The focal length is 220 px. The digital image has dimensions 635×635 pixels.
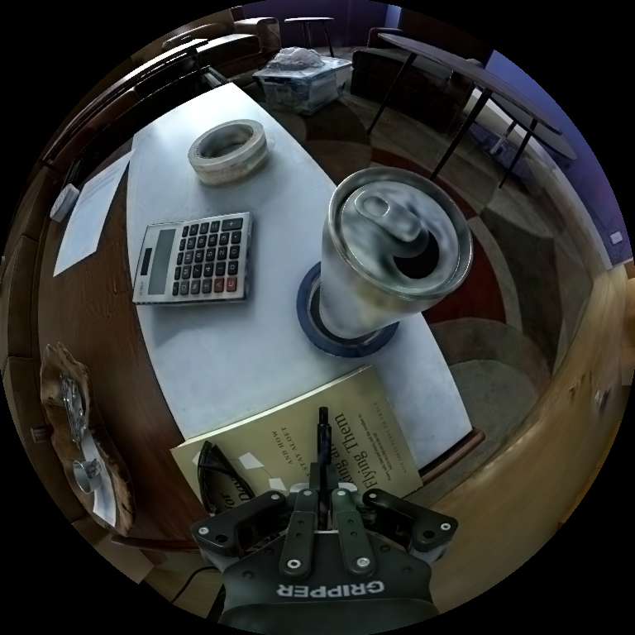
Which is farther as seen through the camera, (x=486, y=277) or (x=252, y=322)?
(x=486, y=277)

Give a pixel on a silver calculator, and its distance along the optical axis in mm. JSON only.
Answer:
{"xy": [212, 264], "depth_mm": 207}

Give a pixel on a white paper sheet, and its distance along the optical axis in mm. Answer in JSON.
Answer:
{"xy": [92, 213], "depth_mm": 250}

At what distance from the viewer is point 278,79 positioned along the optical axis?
1.860 feet

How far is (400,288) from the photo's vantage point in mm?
64

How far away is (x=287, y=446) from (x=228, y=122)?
1.349 ft

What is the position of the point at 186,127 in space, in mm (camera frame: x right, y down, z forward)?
(-267, -386, 275)

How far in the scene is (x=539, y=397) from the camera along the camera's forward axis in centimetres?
55.6

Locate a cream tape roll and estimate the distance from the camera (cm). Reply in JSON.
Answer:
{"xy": [211, 169], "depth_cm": 20.8}

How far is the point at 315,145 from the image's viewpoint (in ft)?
2.418

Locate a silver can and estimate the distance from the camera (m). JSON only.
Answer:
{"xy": [366, 243], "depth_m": 0.065}

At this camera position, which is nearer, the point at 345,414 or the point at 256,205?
the point at 345,414

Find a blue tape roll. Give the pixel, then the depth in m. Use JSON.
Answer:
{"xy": [307, 282], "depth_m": 0.194}

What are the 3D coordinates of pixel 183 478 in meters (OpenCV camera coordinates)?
(-0.162, 0.194, 0.183)

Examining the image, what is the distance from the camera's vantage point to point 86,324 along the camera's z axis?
0.213m

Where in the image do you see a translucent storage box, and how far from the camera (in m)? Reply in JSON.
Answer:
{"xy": [295, 97], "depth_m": 0.671}

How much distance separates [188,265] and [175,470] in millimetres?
245

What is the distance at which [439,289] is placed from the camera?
0.214 ft

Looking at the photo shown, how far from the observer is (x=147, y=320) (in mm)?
213

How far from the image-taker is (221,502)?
0.147 metres

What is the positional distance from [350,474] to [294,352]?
124 millimetres

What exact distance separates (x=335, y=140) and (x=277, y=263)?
892 millimetres

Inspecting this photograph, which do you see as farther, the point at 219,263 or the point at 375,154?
the point at 375,154
